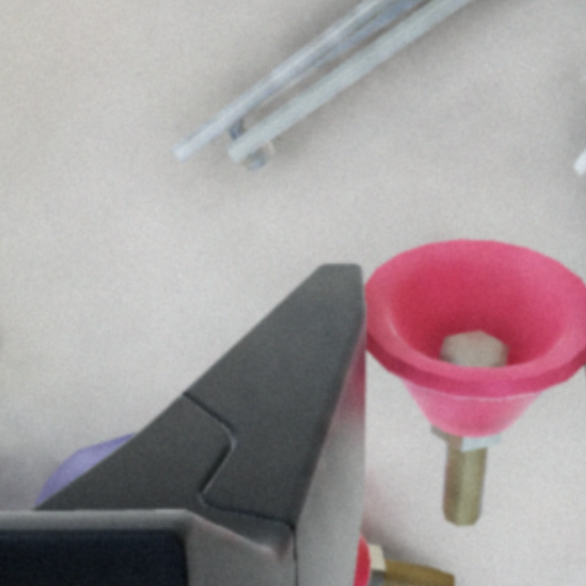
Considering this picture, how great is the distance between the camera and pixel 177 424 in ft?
0.236

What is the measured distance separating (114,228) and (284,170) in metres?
0.028

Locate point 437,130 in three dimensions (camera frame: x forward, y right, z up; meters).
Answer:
(0.171, 0.022, 0.024)

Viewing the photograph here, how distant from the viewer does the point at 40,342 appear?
7.17 inches

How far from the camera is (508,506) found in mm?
187

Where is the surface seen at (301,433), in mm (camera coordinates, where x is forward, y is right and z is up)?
(70, 1, -9)

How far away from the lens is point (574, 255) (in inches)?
6.88

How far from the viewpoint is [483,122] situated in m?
0.170

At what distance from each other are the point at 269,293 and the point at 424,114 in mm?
36

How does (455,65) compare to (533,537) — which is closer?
(455,65)

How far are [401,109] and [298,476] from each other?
4.44 inches

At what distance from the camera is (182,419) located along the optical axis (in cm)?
7.3

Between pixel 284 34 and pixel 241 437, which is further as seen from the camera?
pixel 284 34

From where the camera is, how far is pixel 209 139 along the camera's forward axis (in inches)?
6.02

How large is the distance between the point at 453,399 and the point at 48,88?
0.309ft

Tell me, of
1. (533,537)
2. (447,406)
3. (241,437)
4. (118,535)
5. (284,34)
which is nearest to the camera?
(118,535)

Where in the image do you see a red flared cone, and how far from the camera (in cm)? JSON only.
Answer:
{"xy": [442, 317], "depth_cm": 11.4}

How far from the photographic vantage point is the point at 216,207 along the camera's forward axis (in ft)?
0.574
